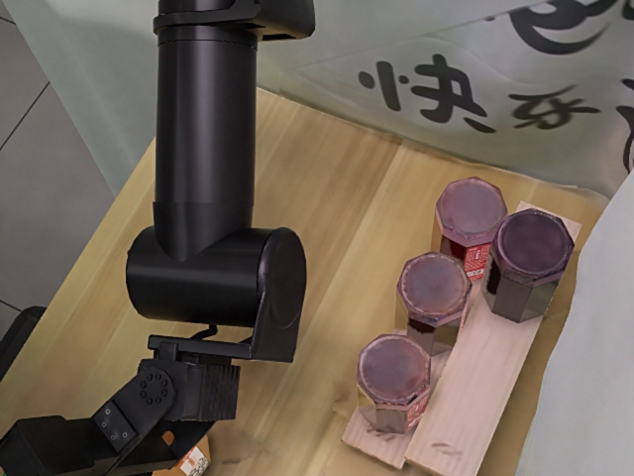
Question: What's the extra depth of the spot at <3, 105> beyond the spot at <191, 317>?
A. 294.3 cm
B. 138.3 cm
Answer: B

Question: What's the extra depth of the spot at <455, 217> beyond the spot at <170, 391>?
A. 23.8 cm
B. 38.0 cm
C. 60.7 cm
Answer: A

Question: What's the extra depth of the spot at <457, 462> beyond the spot at <149, 467>?
A. 13.3 cm
B. 20.7 cm
Answer: A

Question: What's the extra depth of the dark jam jar at <505, 290> beyond the spot at <157, 211>?
A. 31.1 cm
B. 14.2 cm
C. 6.5 cm
Answer: B

